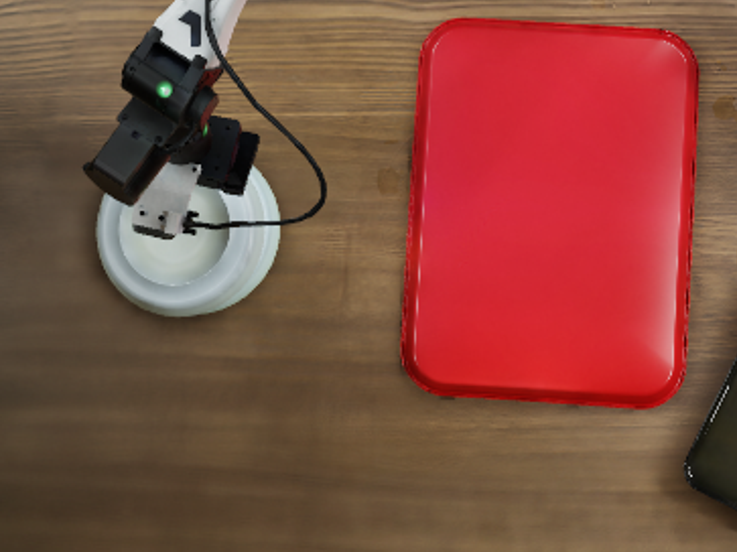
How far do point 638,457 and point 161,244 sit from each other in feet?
1.791

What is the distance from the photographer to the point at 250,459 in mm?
2446

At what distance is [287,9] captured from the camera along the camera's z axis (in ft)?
8.233

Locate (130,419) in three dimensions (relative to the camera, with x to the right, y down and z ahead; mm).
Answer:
(-250, 150, 2456)

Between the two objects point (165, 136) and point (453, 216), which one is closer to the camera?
point (165, 136)

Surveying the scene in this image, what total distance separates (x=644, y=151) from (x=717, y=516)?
1.278 ft

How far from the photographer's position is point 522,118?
97.05 inches

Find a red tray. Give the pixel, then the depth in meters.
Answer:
(534, 266), 2.444 meters

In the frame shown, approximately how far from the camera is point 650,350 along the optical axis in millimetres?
2428

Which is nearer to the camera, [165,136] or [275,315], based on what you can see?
[165,136]

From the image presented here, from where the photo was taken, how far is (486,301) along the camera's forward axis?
8.006ft

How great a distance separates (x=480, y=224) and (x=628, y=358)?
0.685ft

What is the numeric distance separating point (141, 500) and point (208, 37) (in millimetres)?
578

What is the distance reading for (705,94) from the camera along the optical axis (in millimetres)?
2483

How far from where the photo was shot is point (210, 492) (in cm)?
244.3

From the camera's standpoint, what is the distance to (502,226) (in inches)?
96.47

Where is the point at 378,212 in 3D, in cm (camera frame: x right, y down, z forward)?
(1.1, -6.8, 247.7)
